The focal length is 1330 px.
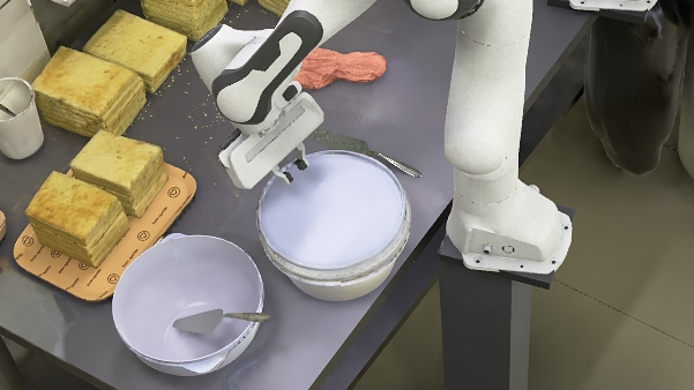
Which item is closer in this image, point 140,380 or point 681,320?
point 140,380

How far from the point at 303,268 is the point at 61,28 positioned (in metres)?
1.110

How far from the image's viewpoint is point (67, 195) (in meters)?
2.417

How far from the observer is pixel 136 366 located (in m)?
2.300

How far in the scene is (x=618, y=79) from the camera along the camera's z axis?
3.182m

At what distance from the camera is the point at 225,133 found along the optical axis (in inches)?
102.98

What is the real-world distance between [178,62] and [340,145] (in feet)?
1.372

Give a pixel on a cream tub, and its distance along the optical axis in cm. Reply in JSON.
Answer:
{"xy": [345, 293], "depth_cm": 230.9}

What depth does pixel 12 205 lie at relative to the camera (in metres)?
2.547

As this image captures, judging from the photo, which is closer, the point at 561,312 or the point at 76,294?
the point at 76,294

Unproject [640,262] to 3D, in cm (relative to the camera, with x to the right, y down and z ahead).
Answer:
(73.8, 17.0, 333.9)

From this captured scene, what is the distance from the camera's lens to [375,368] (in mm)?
3215

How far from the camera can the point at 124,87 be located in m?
2.604

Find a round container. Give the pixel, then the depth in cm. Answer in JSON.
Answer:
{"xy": [334, 235], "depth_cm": 228.4}

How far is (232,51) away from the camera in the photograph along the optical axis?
7.058ft

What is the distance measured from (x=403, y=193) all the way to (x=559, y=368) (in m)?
1.030

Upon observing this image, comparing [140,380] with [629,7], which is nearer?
[140,380]

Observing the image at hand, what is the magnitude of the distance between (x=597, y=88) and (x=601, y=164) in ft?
1.042

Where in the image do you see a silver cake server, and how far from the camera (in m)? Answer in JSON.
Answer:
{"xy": [331, 137], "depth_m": 2.582}

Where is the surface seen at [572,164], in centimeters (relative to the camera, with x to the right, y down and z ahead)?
(60.3, -8.2, 355.1)

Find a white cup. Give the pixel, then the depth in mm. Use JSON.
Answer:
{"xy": [16, 92], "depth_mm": 2603}
